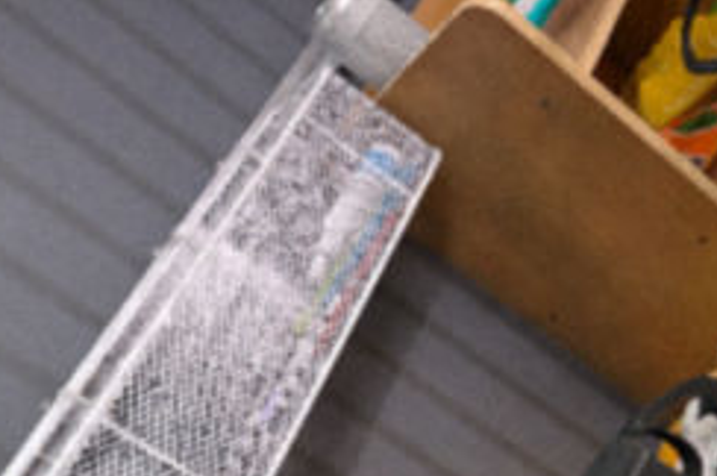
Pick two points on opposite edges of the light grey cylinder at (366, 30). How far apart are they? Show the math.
Actual span ≈ 5.7 cm
Endpoints: (341, 61), (392, 0)
Apparent span = sqrt((392 - 341)^2 + (61 - 0)^2) = 80 px
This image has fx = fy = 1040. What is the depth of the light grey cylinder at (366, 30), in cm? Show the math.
Depth = focal length * actual span / apparent span = 1040 * 5.7 / 80 = 74.1 cm
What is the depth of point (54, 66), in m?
0.74
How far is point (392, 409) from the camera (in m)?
0.82
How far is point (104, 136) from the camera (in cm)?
74.5
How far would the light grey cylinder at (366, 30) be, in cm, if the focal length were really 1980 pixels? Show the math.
Depth = focal length * actual span / apparent span = 1980 * 5.7 / 80 = 141.1 cm
